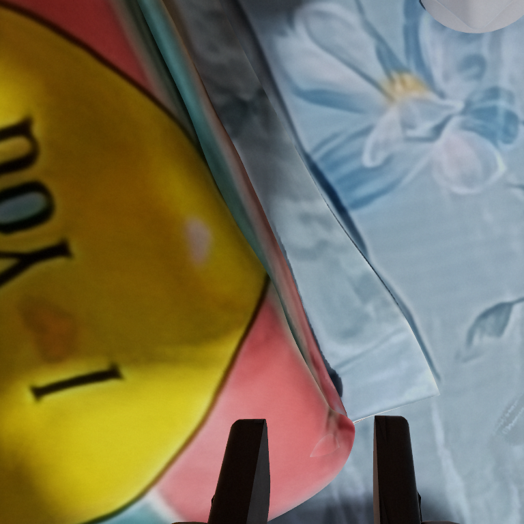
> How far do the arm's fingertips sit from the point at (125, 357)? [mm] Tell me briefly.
About 265 millimeters straight-line.
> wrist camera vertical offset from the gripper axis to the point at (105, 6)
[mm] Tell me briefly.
Go 66 millimeters up.
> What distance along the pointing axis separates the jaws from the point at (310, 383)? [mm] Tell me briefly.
The point at (310, 383): 233 millimeters.
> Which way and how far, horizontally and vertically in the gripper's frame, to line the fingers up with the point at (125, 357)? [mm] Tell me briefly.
Go 114 millimeters left and 107 millimeters down.
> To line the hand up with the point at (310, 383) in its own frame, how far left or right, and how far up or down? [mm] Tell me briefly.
It's 16 millimeters left and 136 millimeters down.
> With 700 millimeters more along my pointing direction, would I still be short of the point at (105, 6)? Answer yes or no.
no
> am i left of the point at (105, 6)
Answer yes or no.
no
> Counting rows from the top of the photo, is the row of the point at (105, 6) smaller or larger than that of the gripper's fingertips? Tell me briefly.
The row number is smaller for the point at (105, 6).
